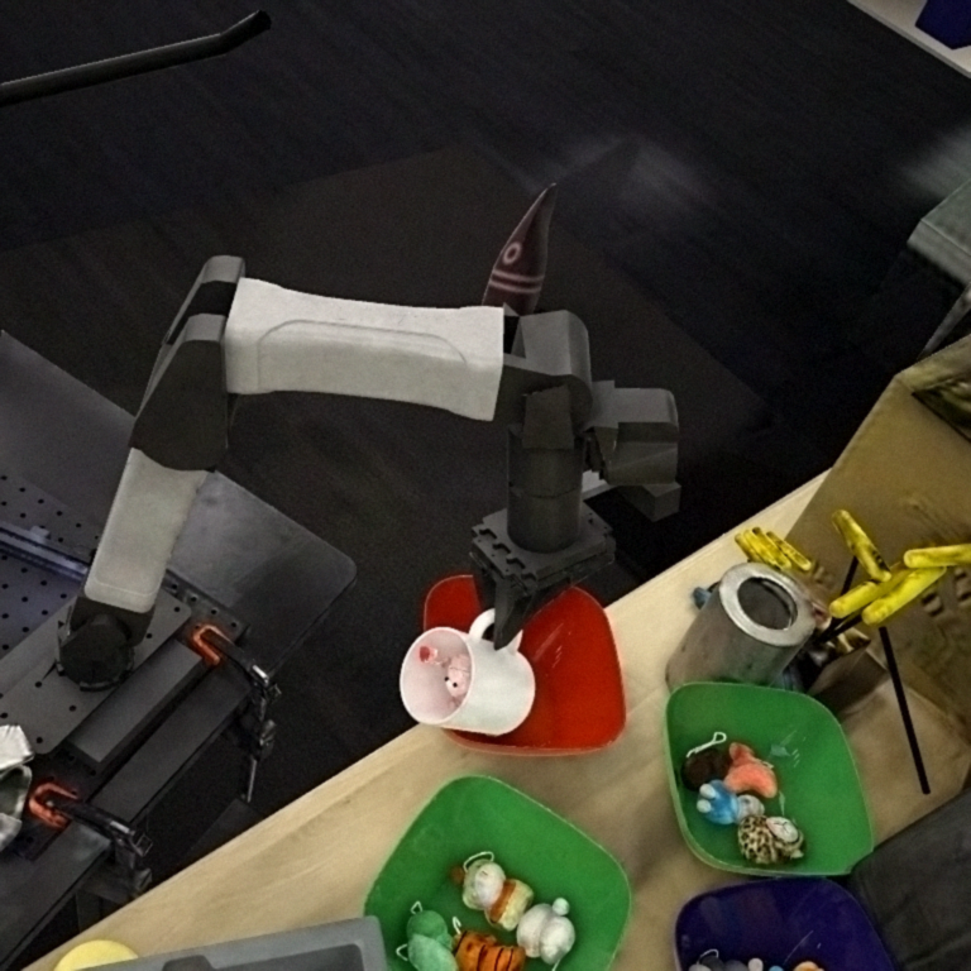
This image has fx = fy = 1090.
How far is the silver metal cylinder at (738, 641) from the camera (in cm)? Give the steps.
True span ≈ 10.1 cm
Endpoints: (697, 613), (782, 670)
Apparent span = sqrt((782 - 697)^2 + (670 - 613)^2) = 102 px
Distance from the camera = focal length * true span / apparent span = 1090 * 10.1 / 102 = 107.9 cm
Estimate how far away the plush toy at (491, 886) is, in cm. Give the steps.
True span ≈ 4.0 cm
Endpoints: (472, 908), (504, 873)
Apparent span = sqrt((504 - 472)^2 + (908 - 873)^2) = 47 px
Distance from the camera = focal length * true span / apparent span = 1090 * 4.0 / 47 = 92.8 cm
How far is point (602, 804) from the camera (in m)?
1.08
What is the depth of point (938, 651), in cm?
121.8
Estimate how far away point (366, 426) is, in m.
2.60
